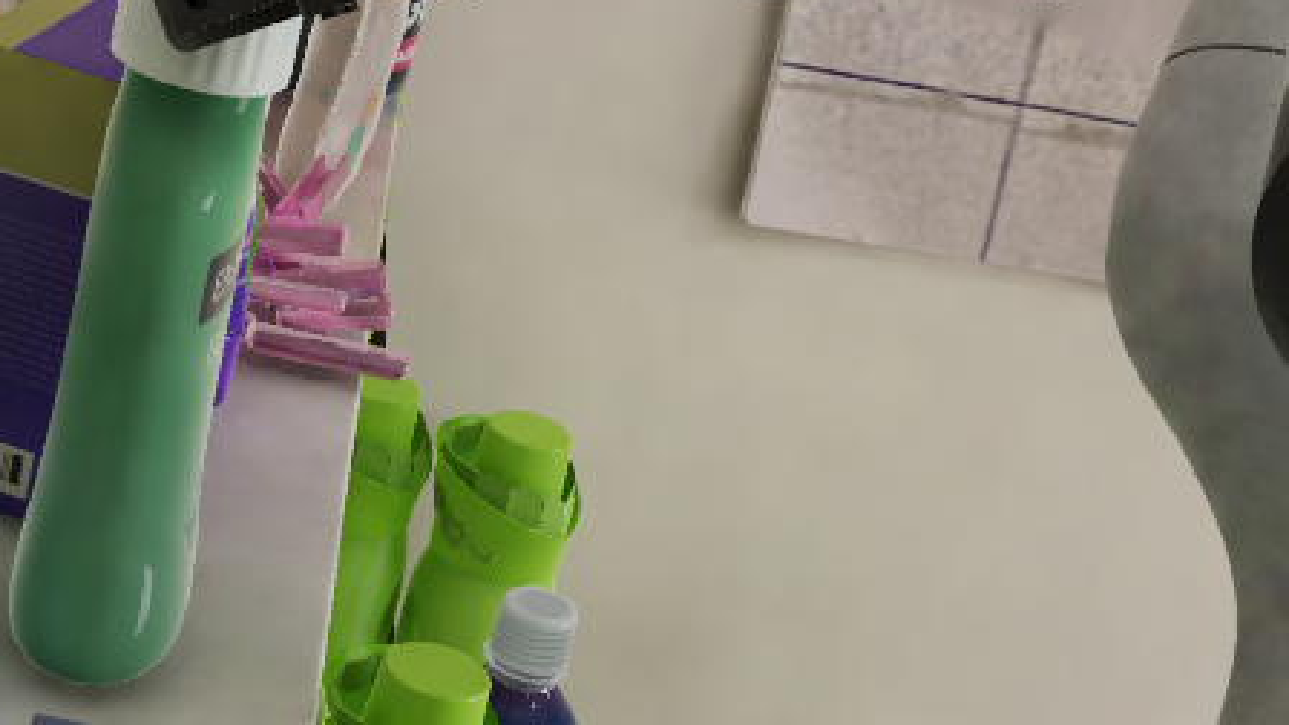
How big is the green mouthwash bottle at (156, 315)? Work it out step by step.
Actual size ≈ 14.4 cm
Opposite edges: (79, 684), (203, 92)
Size in pixels = √((203 − 79)² + (684 − 92)²) = 605 px
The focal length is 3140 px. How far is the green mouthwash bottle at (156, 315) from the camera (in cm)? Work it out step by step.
Depth = focal length × actual size / size in pixels = 3140 × 14.4 / 605 = 74.7 cm
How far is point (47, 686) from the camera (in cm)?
74.4
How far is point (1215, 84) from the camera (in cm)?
84.3
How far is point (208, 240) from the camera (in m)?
0.71
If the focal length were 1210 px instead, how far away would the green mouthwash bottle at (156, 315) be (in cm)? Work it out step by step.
Depth = focal length × actual size / size in pixels = 1210 × 14.4 / 605 = 28.8 cm
